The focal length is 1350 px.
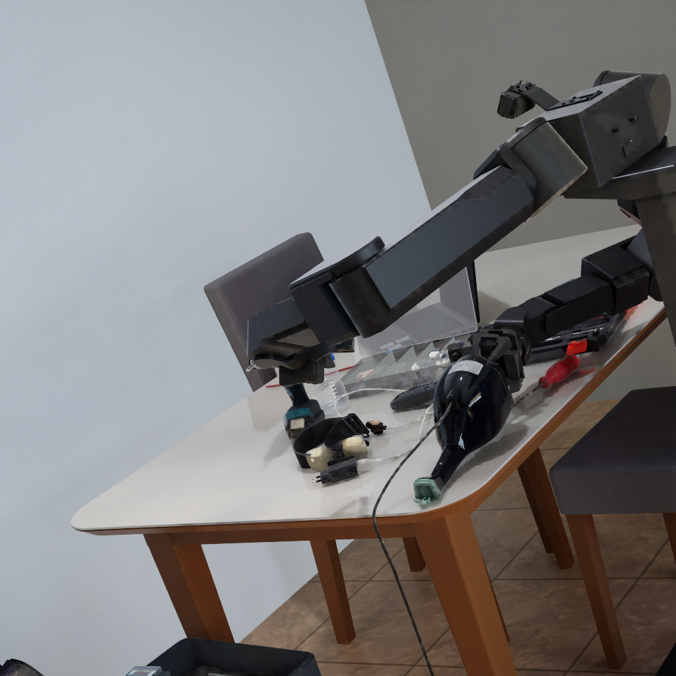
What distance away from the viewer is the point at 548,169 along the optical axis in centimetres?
192.9

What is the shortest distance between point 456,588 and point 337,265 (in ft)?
2.39

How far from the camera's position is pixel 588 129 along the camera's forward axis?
2010mm

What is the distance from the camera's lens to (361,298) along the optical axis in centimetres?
174.0

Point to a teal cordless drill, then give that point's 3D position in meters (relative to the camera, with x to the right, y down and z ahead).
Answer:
[294, 415], at (-0.084, 0.150, 2.622)

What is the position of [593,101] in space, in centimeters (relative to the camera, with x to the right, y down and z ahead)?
(39.0, -36.1, 206.5)

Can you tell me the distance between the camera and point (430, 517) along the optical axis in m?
2.09

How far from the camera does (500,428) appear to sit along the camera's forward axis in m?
2.21

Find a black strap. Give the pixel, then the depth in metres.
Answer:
[344, 429], 2.442 metres

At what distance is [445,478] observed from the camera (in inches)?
83.35

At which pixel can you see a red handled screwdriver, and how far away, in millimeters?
[558, 368], 2431 millimeters

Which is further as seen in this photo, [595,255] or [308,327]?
[595,255]

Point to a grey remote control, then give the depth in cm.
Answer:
(413,397), 255.1 cm

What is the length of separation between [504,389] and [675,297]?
32.2 centimetres

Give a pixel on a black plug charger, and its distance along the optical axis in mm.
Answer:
(343,469), 2305 mm

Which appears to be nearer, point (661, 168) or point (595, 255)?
point (661, 168)

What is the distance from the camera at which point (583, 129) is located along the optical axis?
2002 mm

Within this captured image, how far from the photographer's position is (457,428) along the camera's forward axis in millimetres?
2179

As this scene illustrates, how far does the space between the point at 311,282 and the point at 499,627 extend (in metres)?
0.80

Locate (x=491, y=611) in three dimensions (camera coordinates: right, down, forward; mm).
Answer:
(258, 459, 2270)

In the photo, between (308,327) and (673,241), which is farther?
(673,241)

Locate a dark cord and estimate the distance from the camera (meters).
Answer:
(430, 669), 2.163 meters

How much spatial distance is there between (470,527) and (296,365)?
0.42 m
